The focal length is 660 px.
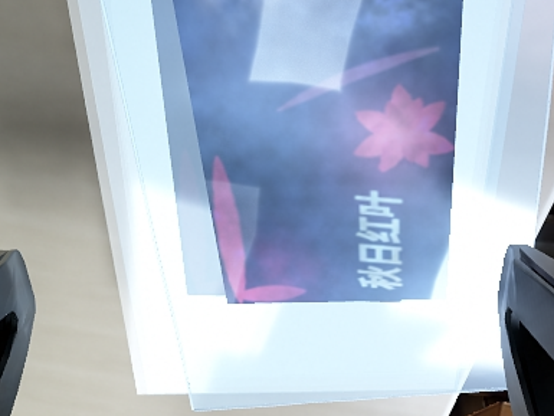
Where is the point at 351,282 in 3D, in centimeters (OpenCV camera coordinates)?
(1.6, 1.6, 14.0)

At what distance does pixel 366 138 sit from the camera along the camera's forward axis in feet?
0.398

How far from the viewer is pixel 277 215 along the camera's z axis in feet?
0.433

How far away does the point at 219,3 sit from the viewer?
0.359 feet

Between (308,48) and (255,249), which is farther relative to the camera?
(255,249)

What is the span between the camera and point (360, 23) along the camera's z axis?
11.0 cm

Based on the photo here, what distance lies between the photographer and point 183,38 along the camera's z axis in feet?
0.371

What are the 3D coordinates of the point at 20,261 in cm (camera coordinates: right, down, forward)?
(-4.5, 0.9, 12.1)

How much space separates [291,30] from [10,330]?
0.070 m

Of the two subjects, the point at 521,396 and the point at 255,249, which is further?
the point at 255,249

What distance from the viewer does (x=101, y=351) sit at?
0.191 meters

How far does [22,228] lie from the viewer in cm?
16.9

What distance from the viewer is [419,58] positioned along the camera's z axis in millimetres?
112

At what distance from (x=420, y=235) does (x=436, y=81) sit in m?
0.033

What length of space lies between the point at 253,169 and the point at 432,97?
0.036 m

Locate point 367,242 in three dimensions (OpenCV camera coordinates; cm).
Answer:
(1.9, 0.7, 13.4)

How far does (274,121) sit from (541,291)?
2.17 inches

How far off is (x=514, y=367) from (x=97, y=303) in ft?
0.376

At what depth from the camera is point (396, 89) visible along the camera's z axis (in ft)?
0.380
